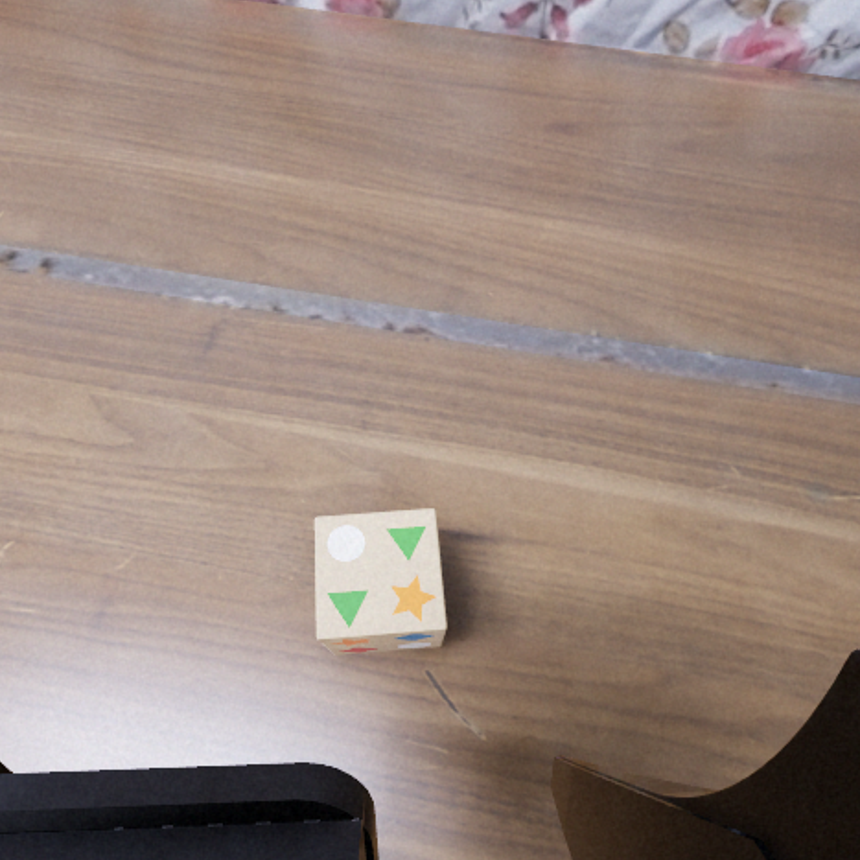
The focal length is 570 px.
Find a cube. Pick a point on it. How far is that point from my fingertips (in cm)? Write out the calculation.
Where the fingertips would meet: pixel (412, 775), depth ≈ 15.2 cm
Cube: pixel (378, 579), depth ≈ 21.9 cm
Forward = object depth − fingertip depth = 21.9 − 15.2 = 6.7 cm
Right of the fingertips ≈ -1.4 cm
Down from the fingertips ≈ -4.4 cm
Straight-line distance = √(forward² + right² + down²) = √(6.7² + (-1.4)² + (-4.4)²) = 8.1 cm
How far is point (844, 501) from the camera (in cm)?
28.5
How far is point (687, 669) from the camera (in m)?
0.255
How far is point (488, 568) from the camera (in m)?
0.271
